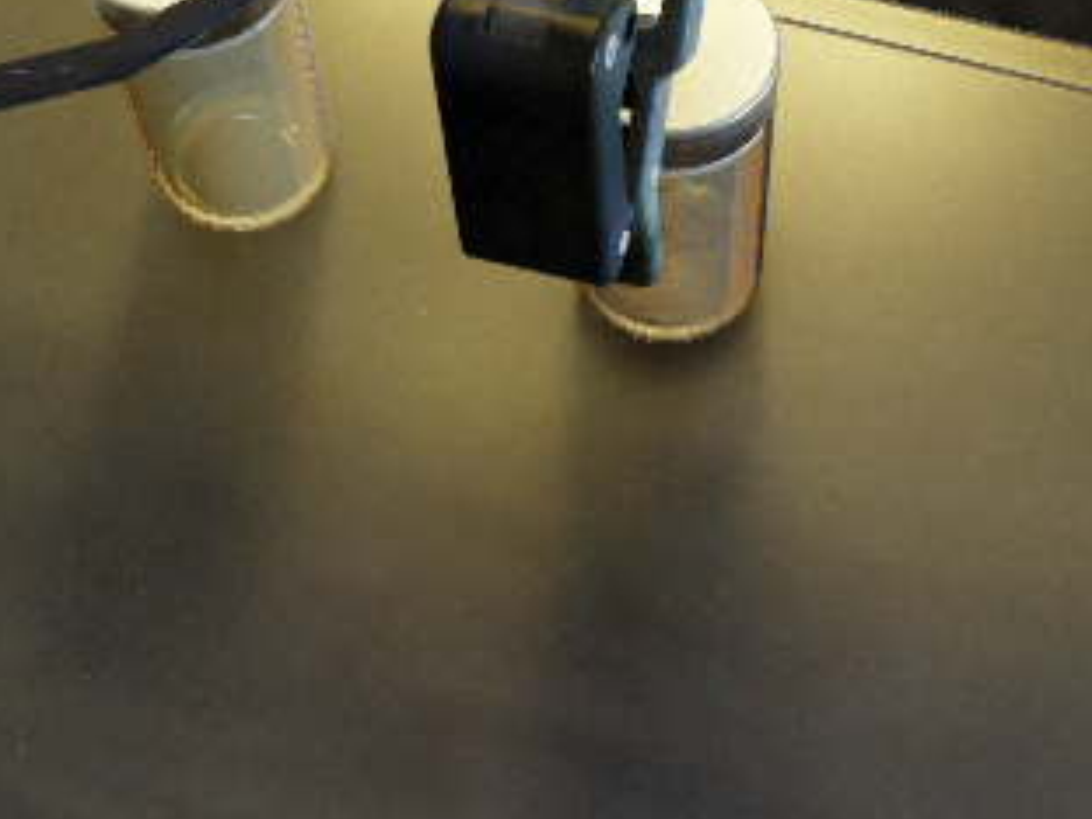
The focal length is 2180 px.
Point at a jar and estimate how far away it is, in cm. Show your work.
Pixel: (239, 155)
Edge pixels: (142, 143), (321, 83)
Span in the image = sqrt((321 - 142)**2 + (143 - 83)**2) = 189 px
Physical span ~ 4.3 cm
Distance from the camera = focal length * physical span / span in the image = 2180 * 4.3 / 189 = 49.6 cm
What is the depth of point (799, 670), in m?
0.457
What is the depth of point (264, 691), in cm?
45.7
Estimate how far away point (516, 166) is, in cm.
34.5
